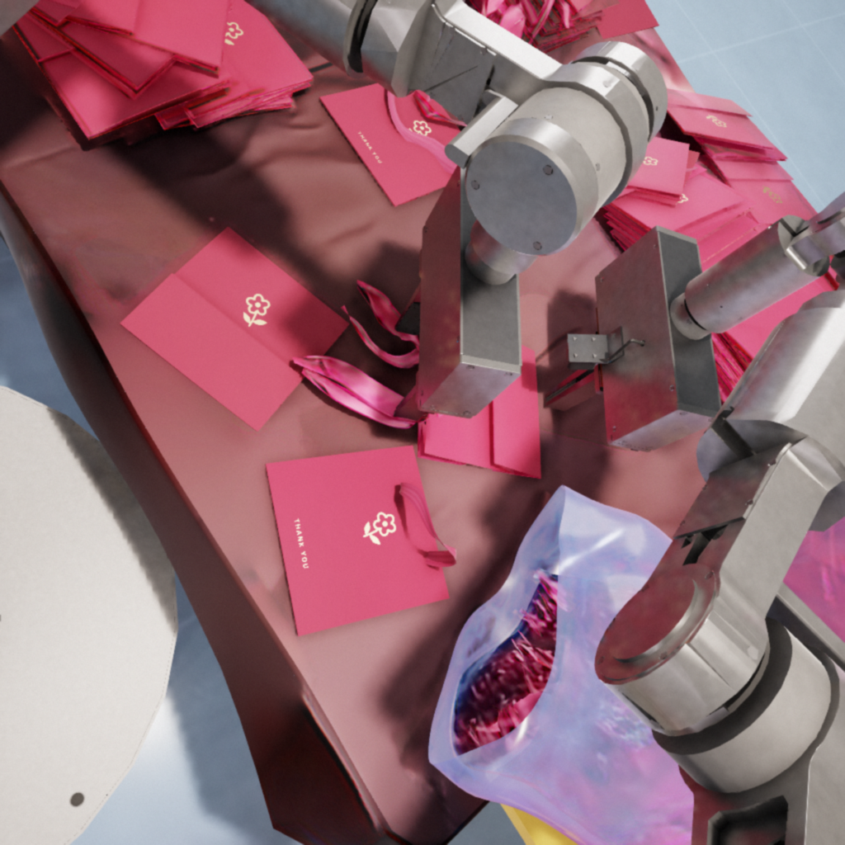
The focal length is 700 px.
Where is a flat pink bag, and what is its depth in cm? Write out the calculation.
Pixel: (218, 318)
Endpoints: (171, 273), (302, 378)
Size in pixels = sqrt((302 - 171)^2 + (378 - 273)^2) = 168 px
True size ≈ 13.7 cm
Distance = focal length * true size / size in pixels = 700 * 13.7 / 168 = 57.1 cm
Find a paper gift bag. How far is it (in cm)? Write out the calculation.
Pixel: (354, 569)
Endpoints: (350, 453), (381, 615)
Size in pixels = sqrt((381 - 350)^2 + (615 - 453)^2) = 165 px
True size ≈ 13.5 cm
Distance = focal length * true size / size in pixels = 700 * 13.5 / 165 = 57.3 cm
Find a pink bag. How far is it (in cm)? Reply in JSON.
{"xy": [488, 445], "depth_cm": 65.6}
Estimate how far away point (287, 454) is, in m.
0.576
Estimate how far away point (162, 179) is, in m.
0.616
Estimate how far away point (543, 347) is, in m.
0.732
